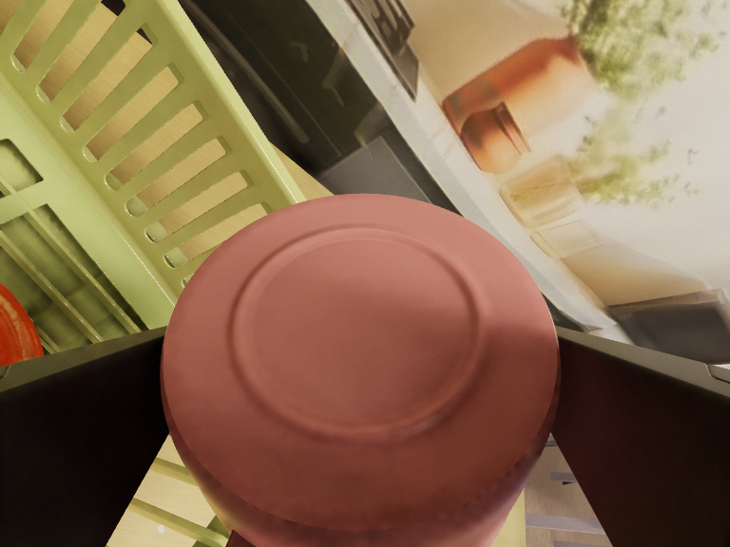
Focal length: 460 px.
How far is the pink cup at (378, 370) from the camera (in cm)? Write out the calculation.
Real size ≈ 6.1 cm
Edge pixels: (160, 370), (560, 370)
Size in pixels = 560 − 160 = 400 px
Distance = focal length × real size ÷ size in pixels = 460 × 6.1 ÷ 400 = 7.0 cm
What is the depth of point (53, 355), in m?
0.068
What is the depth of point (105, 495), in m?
0.068
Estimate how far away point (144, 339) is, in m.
0.080
